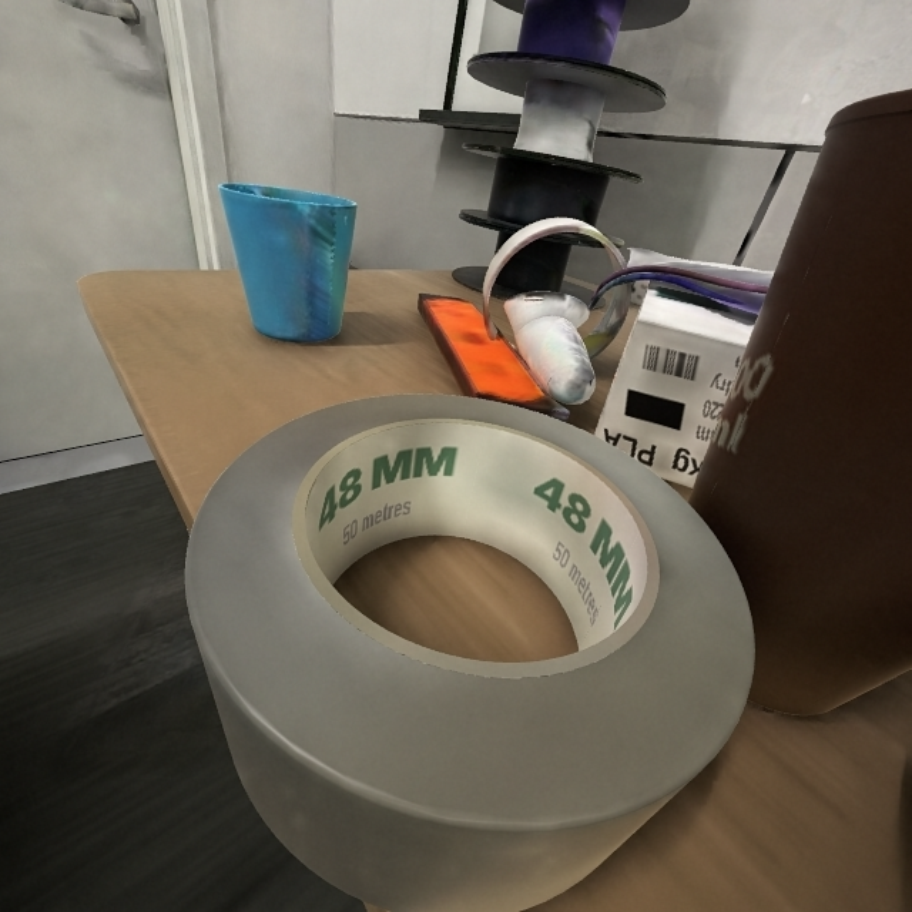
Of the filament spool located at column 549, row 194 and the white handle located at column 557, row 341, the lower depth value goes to the white handle.
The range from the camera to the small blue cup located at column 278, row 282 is 10.1 in.
